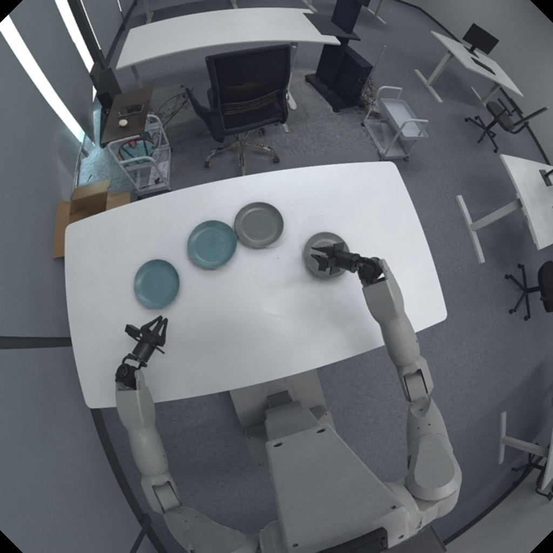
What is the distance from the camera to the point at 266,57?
884mm

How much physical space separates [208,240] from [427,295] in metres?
0.934

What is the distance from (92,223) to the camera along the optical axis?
90.0cm

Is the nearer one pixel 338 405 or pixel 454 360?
pixel 338 405

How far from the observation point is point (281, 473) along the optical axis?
1.416 ft

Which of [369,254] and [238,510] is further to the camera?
[238,510]

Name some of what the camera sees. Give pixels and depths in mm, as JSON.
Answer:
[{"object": "office chair", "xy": [241, 76], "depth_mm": 974}, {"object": "teal plate", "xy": [211, 236], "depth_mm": 933}, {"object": "grey plate", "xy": [267, 222], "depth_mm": 964}]

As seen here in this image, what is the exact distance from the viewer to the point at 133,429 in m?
0.578

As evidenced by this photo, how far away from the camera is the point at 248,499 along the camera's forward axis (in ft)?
4.511

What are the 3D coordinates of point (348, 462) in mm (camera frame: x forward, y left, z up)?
(409, -142, -370)

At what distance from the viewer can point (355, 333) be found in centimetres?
92.8

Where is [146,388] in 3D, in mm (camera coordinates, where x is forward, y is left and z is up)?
(658, 391, -335)

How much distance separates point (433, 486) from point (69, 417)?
66.43 inches

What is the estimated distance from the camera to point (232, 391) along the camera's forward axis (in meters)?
1.308

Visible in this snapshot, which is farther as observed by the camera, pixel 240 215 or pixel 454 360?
pixel 454 360

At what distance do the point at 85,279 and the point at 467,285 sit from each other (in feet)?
8.824

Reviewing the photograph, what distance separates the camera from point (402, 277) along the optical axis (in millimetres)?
992

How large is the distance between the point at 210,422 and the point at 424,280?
150.9 cm
